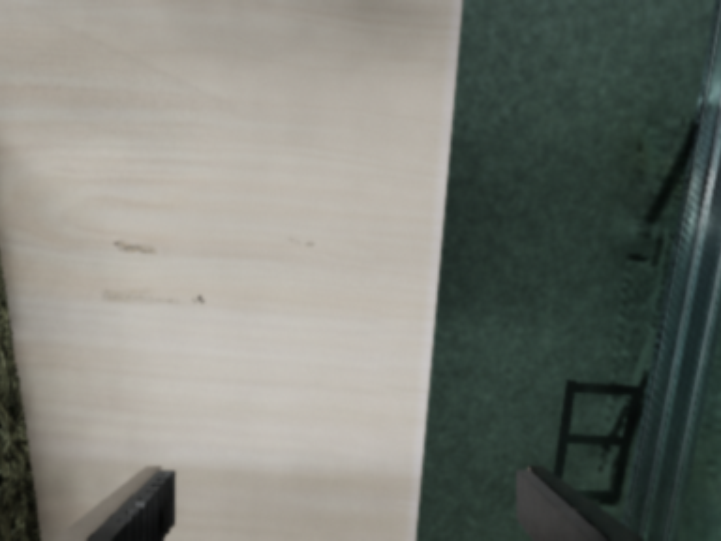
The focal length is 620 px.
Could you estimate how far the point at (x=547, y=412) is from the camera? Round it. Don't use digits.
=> One hundred centimetres
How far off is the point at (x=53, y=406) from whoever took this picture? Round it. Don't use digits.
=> Thirty-two centimetres
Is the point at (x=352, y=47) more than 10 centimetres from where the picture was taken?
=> Yes
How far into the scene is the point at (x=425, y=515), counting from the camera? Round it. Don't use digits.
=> One hundred two centimetres
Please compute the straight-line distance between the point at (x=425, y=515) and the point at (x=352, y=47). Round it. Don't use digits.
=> Eighty-nine centimetres
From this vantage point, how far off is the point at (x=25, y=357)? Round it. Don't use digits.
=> Thirty-one centimetres
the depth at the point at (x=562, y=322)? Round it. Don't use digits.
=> Ninety-seven centimetres
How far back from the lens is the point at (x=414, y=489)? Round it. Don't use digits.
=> Thirty-three centimetres
